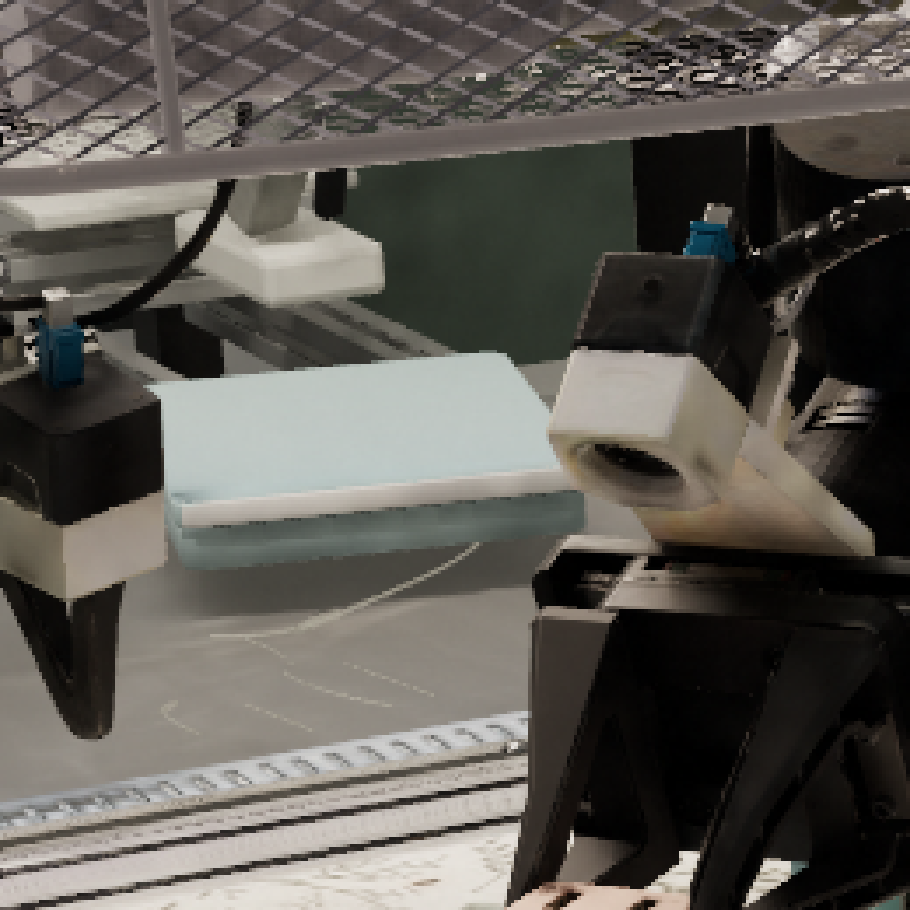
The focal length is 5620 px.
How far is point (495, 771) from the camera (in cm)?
172.4
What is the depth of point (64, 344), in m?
1.305
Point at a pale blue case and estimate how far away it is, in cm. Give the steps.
Location: (498, 519)
Edges: (171, 538), (587, 523)
Apparent span = √((587 − 171)² + (538 − 523)²) = 416 px
Real span ≈ 14.7 cm
Depth = focal length × real span / apparent span = 5620 × 14.7 / 416 = 198.6 cm
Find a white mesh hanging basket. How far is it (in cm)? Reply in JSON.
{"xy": [866, 92], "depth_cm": 85.8}
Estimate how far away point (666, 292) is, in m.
1.178
